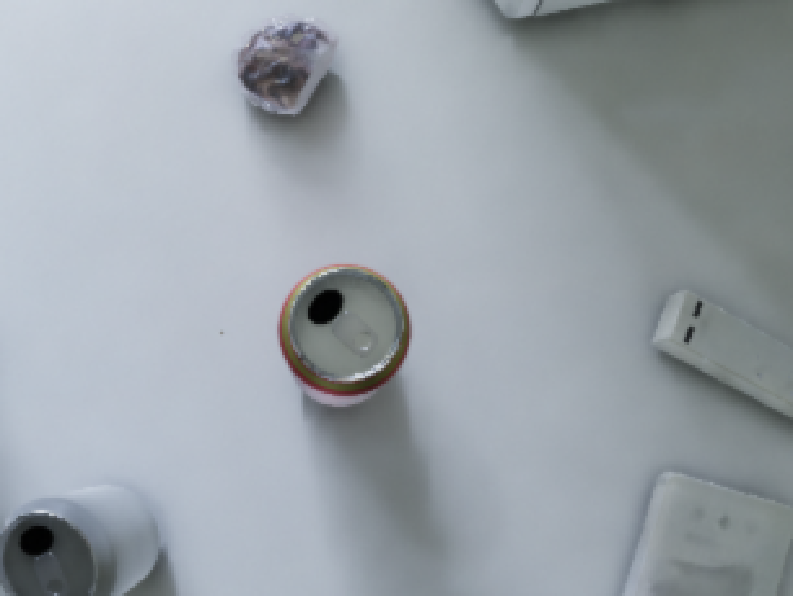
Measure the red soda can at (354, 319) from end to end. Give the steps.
True span ~ 6.5 cm
Opposite edges: (295, 379), (390, 284)
Span in pixels = sqrt((390 - 295)**2 + (379 - 284)**2) = 134 px
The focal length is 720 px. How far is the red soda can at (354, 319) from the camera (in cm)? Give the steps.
Distance = focal length * true span / span in pixels = 720 * 6.5 / 134 = 34.9 cm
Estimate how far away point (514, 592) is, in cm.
44.4
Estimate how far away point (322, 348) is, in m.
0.33
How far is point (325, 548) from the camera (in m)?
0.43
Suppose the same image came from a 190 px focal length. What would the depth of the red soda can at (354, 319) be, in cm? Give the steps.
Distance = focal length * true span / span in pixels = 190 * 6.5 / 134 = 9.2 cm
